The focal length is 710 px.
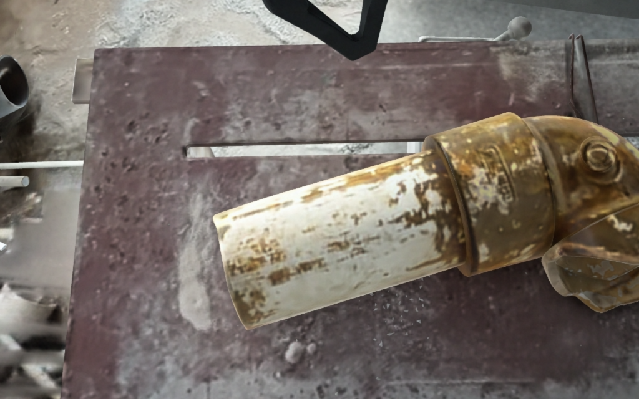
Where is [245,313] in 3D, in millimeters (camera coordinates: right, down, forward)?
(-43, 66, 412)

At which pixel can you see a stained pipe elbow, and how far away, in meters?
[316, 241], 0.407 meters

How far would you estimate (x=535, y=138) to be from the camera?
1.354 feet

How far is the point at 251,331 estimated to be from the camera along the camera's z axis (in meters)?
0.476

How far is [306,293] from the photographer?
41.4 centimetres

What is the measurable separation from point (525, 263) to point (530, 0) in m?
0.917

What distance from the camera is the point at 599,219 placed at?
0.399m

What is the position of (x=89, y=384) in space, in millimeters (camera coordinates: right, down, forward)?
(-152, 122, 468)

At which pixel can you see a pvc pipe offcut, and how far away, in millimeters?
(57, 163), 1252 millimeters

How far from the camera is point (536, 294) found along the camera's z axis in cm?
47.8

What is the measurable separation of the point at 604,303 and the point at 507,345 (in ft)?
0.226

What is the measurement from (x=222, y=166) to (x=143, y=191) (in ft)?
0.194

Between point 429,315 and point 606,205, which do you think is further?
point 429,315

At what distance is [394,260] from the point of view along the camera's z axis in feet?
1.355

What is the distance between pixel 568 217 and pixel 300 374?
0.645 ft

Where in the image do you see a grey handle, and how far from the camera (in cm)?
[523,27], 68.5 cm

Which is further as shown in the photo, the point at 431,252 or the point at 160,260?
the point at 160,260

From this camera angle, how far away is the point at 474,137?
1.381 ft

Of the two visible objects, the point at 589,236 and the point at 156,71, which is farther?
the point at 156,71

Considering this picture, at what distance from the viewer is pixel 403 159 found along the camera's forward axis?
438 millimetres
